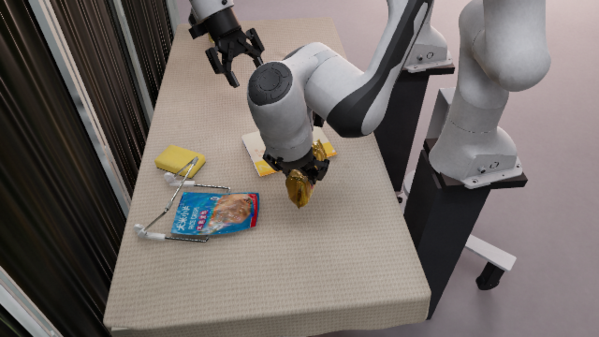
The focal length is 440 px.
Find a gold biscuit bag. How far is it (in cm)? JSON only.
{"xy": [300, 187], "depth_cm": 89.6}
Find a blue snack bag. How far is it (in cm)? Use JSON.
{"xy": [222, 218], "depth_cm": 96.3}
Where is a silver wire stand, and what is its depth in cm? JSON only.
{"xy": [172, 181], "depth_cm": 106.0}
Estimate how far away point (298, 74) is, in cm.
65.0
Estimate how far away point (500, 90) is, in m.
0.927
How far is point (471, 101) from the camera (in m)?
0.932
